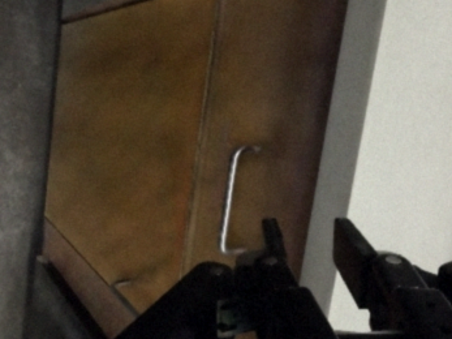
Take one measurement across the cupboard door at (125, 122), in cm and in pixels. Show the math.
Actual span ≈ 45.1 cm
Endpoints: (104, 280), (142, 2)
Apparent span = √((142 - 104)² + (280 - 2)²) = 281 px
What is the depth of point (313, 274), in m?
0.281
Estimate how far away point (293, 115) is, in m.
0.325
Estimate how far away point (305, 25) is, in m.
0.319
